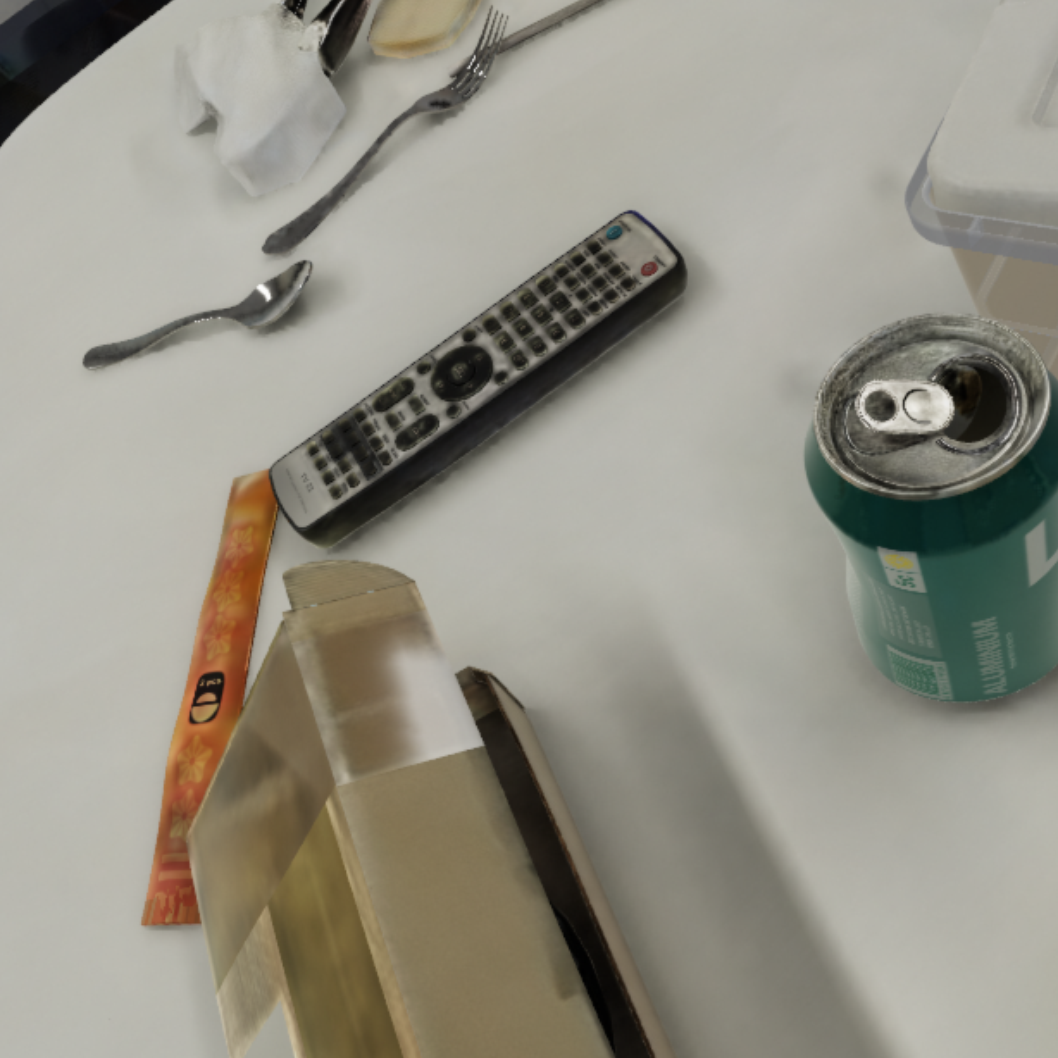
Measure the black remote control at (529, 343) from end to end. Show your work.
Actual size: about 20.4 cm
Opposite edges: (286, 519), (670, 242)
Size in pixels = sqrt((670 - 286)^2 + (519 - 242)^2) = 473 px
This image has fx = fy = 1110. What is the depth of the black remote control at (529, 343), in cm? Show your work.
Depth = focal length * actual size / size in pixels = 1110 * 20.4 / 473 = 47.9 cm
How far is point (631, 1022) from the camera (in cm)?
33.1
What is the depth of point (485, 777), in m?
0.295
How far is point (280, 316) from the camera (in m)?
0.583
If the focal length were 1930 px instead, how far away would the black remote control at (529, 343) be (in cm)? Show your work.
Depth = focal length * actual size / size in pixels = 1930 * 20.4 / 473 = 83.2 cm
